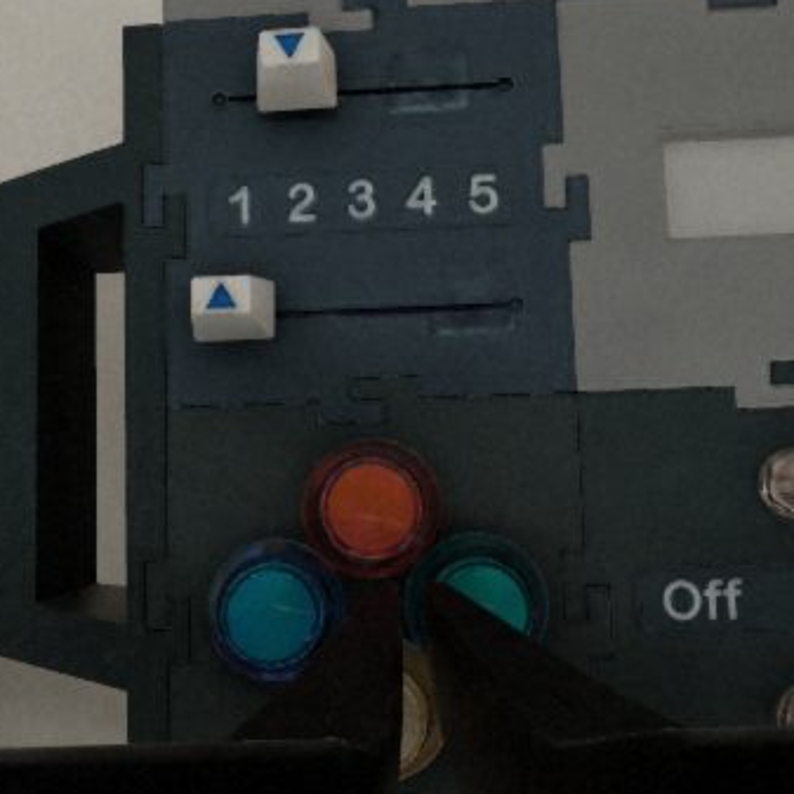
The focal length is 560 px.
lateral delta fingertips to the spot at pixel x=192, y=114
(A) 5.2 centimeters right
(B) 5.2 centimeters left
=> B
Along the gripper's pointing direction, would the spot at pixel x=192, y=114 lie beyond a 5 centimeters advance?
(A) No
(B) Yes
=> B
